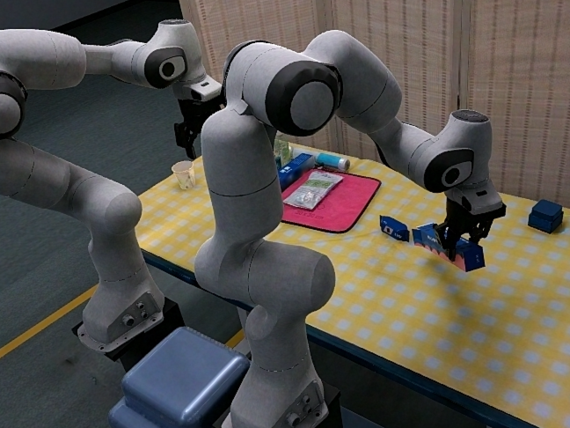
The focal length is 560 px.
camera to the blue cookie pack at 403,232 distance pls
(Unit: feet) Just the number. 5.0
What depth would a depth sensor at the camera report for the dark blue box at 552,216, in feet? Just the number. 4.7
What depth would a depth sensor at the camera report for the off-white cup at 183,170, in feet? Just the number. 6.4
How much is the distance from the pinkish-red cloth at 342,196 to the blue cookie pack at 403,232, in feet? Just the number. 0.9
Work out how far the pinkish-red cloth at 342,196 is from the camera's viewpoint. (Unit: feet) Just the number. 5.7
